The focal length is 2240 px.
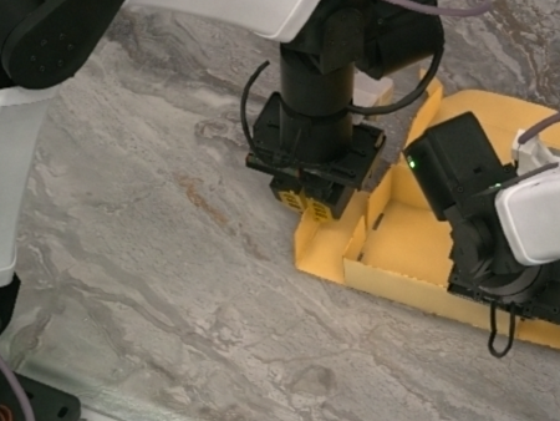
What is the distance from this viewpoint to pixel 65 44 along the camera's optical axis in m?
1.467

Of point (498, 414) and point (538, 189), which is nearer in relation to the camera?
point (538, 189)

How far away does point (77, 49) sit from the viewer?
4.844ft

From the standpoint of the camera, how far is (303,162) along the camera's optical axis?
5.735ft

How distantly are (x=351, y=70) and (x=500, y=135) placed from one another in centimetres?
25.7

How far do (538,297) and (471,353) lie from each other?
0.105 metres

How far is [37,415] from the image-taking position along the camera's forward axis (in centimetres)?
171.5

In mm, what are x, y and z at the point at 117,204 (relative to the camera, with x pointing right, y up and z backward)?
(-136, 5, -1880)

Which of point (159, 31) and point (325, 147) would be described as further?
point (159, 31)

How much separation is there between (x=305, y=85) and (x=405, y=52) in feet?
0.275

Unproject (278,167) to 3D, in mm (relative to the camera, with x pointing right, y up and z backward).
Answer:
(-1, 33, -1712)

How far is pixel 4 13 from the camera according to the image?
4.775ft

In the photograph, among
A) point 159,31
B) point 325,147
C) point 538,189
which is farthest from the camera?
point 159,31

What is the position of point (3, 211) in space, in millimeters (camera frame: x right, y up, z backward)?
(-195, 0, -1580)

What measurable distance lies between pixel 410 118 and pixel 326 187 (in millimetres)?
209

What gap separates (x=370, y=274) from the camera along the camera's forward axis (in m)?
1.789

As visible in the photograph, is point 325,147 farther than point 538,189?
Yes

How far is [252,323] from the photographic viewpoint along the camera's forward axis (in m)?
1.798

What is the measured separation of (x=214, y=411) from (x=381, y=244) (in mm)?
211

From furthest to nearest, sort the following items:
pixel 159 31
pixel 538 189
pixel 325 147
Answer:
1. pixel 159 31
2. pixel 325 147
3. pixel 538 189

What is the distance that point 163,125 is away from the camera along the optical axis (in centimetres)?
193.7

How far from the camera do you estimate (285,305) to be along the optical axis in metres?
1.809

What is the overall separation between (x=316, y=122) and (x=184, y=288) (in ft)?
0.655
